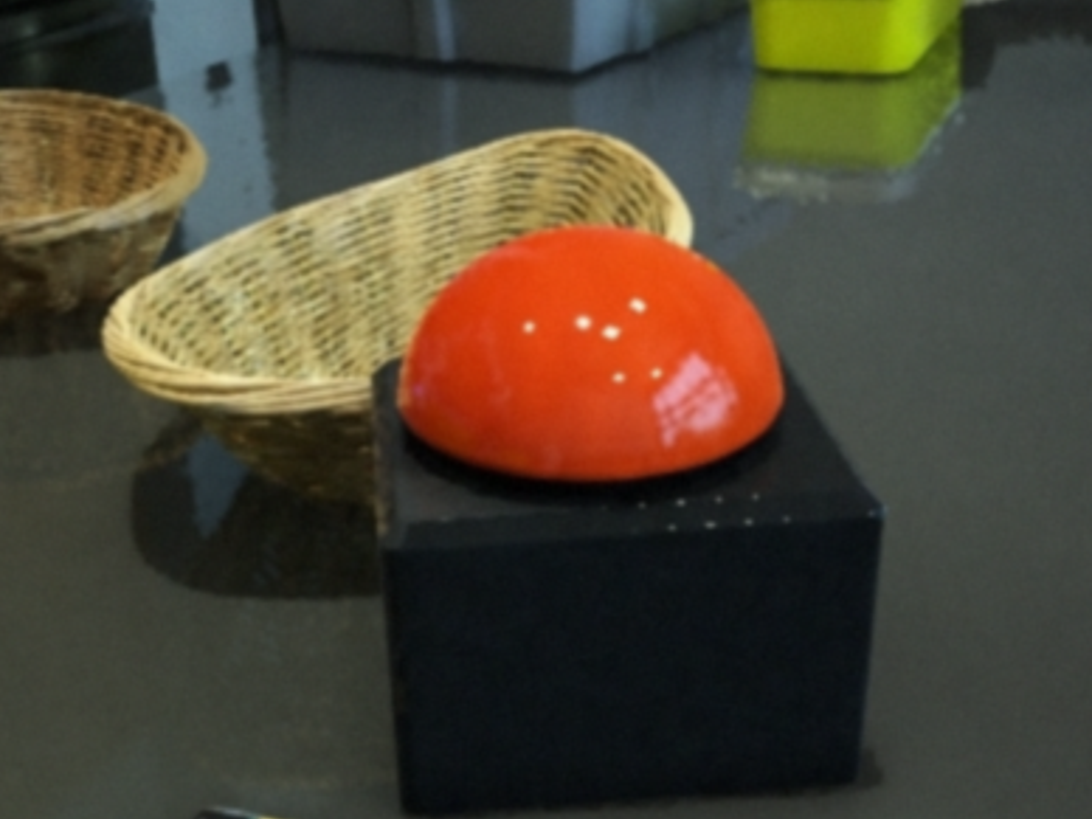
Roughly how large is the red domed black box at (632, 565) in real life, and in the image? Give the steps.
Real size ~ 12.7 cm
Edges: (608, 225), (649, 799)
Apparent size = sqrt((649 - 608)**2 + (799 - 225)**2) = 575 px
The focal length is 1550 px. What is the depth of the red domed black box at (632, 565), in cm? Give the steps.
Distance = focal length * real size / apparent size = 1550 * 12.7 / 575 = 34.2 cm
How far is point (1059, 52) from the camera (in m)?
0.947
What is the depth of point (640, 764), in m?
0.344
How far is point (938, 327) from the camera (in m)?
0.581
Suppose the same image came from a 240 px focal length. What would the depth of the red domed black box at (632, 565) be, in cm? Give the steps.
Distance = focal length * real size / apparent size = 240 * 12.7 / 575 = 5.3 cm
